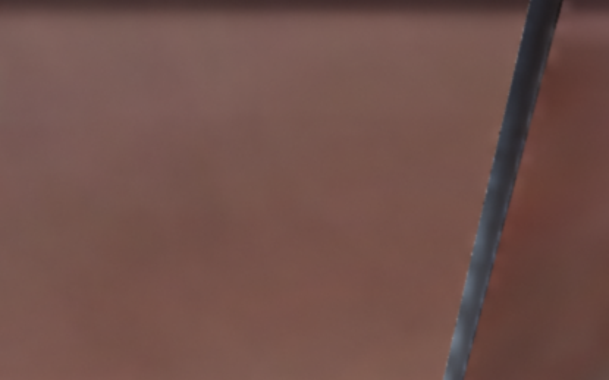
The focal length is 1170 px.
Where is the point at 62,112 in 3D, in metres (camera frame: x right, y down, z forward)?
(-0.034, -0.011, 0.171)

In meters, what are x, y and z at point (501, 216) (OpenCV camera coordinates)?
(0.033, 0.005, 0.197)

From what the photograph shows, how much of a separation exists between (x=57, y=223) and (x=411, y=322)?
0.070 metres

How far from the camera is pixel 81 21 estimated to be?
15.4 cm

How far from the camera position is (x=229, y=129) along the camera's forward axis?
0.569 feet

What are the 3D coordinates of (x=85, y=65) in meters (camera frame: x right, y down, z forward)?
(-0.030, -0.017, 0.162)

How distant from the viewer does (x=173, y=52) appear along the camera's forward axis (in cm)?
15.9

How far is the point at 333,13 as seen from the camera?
15.2 cm

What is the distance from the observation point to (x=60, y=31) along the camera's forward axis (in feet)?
0.512

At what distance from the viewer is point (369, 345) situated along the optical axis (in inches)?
9.18

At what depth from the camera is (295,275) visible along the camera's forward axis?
210 mm

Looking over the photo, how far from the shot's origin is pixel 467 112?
0.554ft

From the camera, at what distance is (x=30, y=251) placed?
0.204 m
